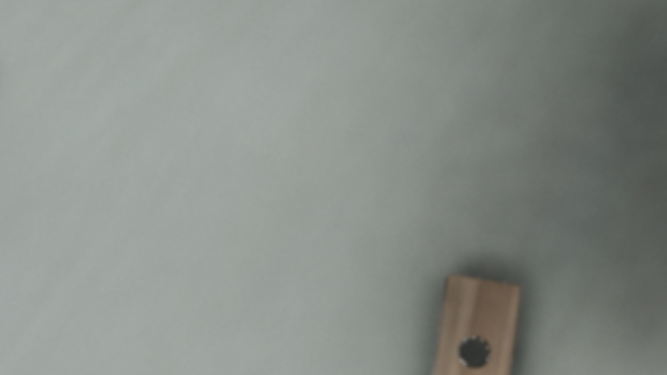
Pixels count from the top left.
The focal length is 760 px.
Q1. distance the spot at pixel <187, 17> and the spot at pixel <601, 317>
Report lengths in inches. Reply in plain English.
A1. Around 5.3 inches.

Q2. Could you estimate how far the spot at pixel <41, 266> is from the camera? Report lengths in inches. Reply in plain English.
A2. 7.5 inches.

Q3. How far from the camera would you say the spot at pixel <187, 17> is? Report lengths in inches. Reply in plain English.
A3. Roughly 8.2 inches.

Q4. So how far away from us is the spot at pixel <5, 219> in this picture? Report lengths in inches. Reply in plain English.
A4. About 7.7 inches.

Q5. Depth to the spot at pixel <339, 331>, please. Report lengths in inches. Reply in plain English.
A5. Maybe 7.4 inches.

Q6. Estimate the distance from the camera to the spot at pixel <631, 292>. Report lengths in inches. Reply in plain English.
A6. Roughly 7.5 inches from the viewpoint.

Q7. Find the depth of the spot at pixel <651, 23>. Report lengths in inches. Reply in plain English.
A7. Approximately 8.2 inches.

